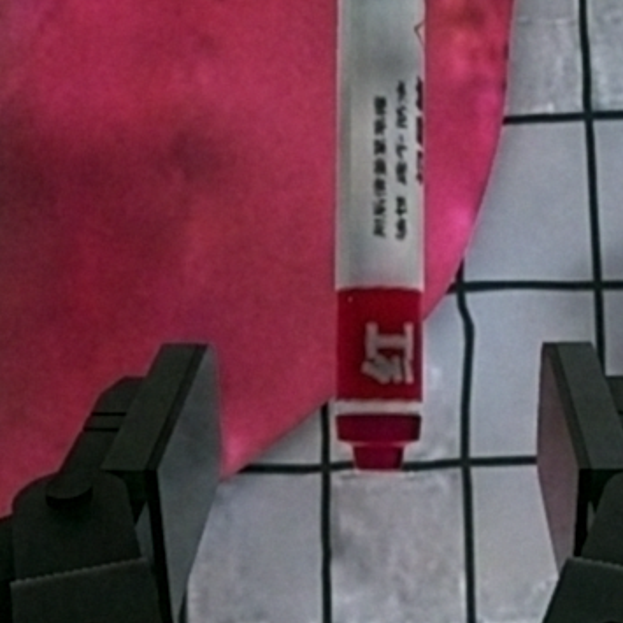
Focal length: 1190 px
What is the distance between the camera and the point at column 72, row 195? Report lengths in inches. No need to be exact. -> 13 inches.
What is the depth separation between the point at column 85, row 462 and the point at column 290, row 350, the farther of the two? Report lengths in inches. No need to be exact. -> 7 inches.
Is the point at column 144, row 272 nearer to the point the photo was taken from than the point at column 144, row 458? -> No.
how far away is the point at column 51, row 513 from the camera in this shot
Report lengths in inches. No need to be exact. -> 5 inches.
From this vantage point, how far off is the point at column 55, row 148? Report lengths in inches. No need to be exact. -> 13 inches.
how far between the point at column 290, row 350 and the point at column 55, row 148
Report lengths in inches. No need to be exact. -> 3 inches.
